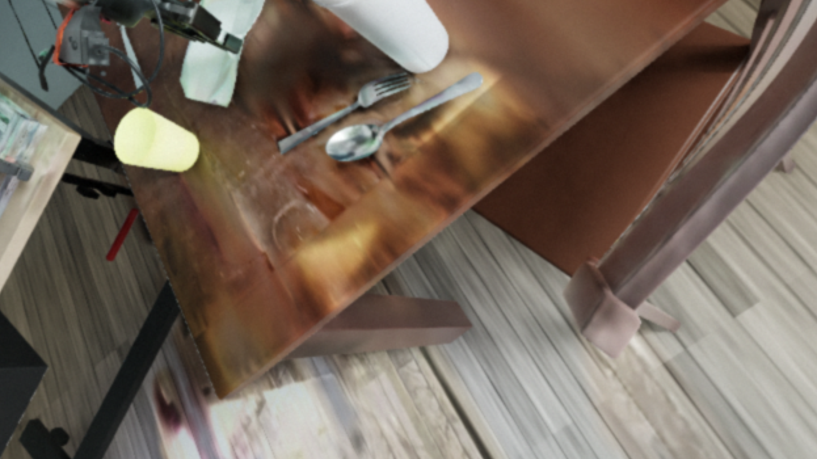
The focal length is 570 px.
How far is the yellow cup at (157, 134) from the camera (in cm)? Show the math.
Actual size ≈ 6.8 cm
Edge pixels: (152, 167), (161, 116)
Size in the image = sqrt((161 - 152)^2 + (167 - 116)^2) = 52 px
Depth = focal length * actual size / size in the image = 570 * 6.8 / 52 = 74.5 cm
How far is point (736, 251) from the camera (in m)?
1.170
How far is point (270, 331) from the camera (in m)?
0.694
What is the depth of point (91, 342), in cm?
188.1
